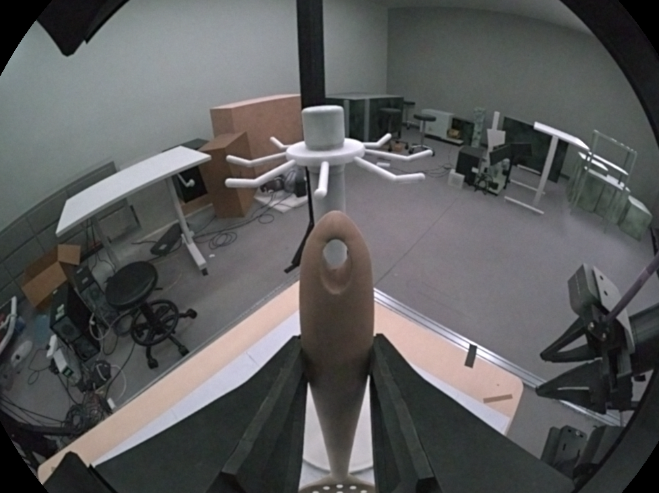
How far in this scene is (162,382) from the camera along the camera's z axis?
0.428m

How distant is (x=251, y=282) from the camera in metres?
1.583

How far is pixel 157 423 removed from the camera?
33.6 cm

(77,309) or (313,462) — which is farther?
(77,309)

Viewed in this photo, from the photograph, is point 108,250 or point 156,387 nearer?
point 156,387

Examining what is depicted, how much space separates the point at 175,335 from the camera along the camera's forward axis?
1241mm

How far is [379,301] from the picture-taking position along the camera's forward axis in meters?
1.408

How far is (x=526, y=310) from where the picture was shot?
4.196ft

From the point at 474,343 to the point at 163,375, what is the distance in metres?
1.603

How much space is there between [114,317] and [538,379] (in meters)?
2.502

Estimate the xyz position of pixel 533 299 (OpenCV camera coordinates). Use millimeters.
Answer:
(1367, 353, 1337)

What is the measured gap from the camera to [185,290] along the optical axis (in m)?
1.522

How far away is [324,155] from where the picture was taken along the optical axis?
0.375 ft

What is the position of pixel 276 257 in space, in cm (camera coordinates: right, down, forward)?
(-36.9, 7.7, 177.2)

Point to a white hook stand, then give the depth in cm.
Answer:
[317, 155], 11.5 cm

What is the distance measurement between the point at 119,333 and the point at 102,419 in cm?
57.6

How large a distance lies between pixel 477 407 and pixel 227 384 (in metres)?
0.469

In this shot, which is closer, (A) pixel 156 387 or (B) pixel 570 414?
(A) pixel 156 387

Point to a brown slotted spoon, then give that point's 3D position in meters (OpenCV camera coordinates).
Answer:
[328, 365], at (-0.001, 0.038, 0.076)
